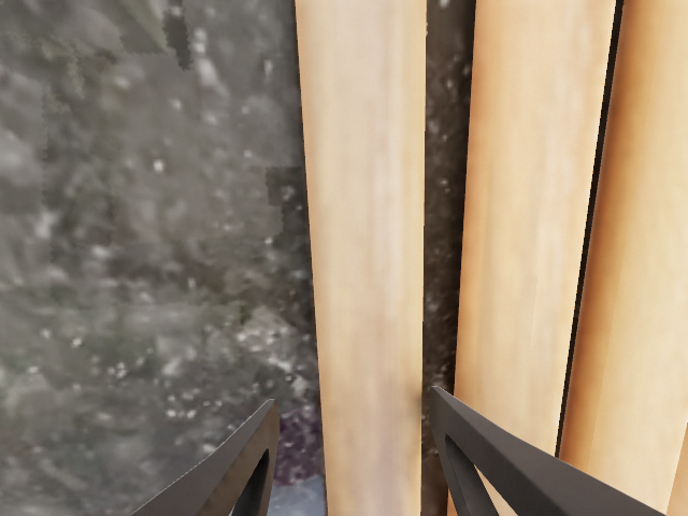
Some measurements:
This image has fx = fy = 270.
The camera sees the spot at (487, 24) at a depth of 8.4 centimetres.
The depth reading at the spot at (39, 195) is 8.9 centimetres.
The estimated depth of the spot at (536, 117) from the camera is 7.8 centimetres.
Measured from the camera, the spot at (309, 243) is 10.8 centimetres away.
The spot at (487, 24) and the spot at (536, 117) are 3.5 centimetres apart.
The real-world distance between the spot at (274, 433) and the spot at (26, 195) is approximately 11.5 centimetres.
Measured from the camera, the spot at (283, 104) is 9.6 centimetres away.
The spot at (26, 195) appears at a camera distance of 8.8 centimetres.
